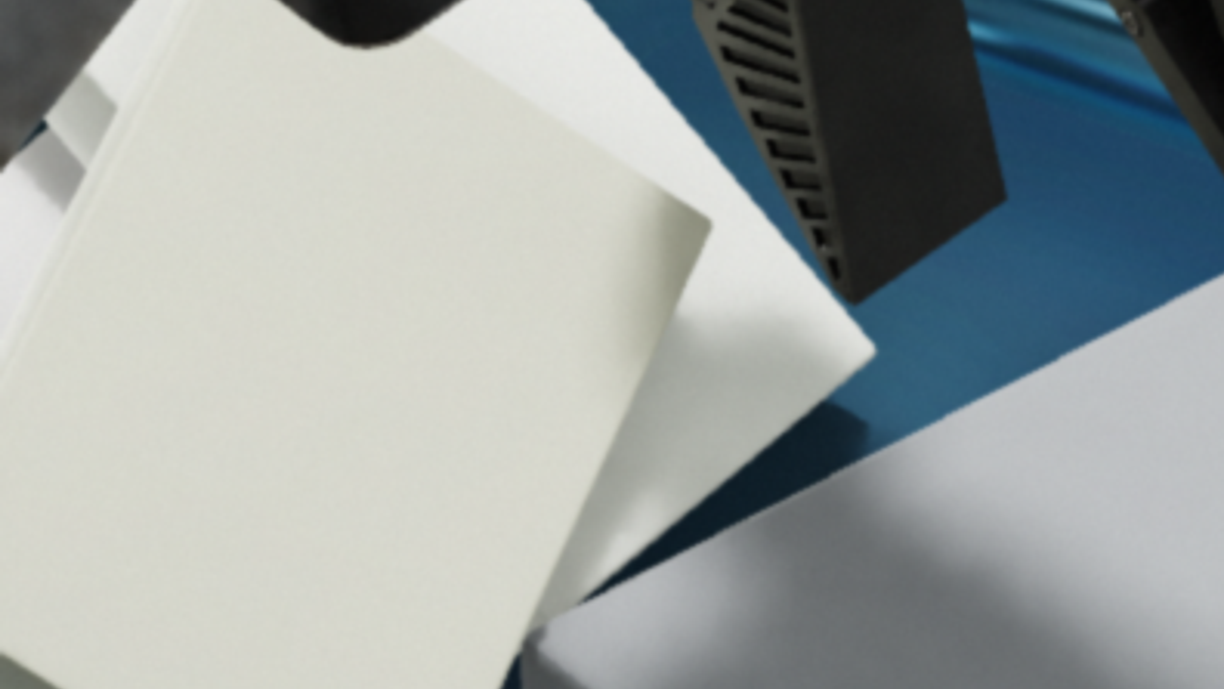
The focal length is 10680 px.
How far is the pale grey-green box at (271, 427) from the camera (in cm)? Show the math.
Actual span: about 7.9 cm
Edges: (15, 309), (558, 559)
Span in the image = sqrt((558 - 15)^2 + (559 - 309)^2) = 598 px
Distance = focal length * actual span / span in the image = 10680 * 7.9 / 598 = 141.1 cm
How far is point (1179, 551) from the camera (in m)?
1.403
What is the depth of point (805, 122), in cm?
139.7
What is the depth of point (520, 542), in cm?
138.0
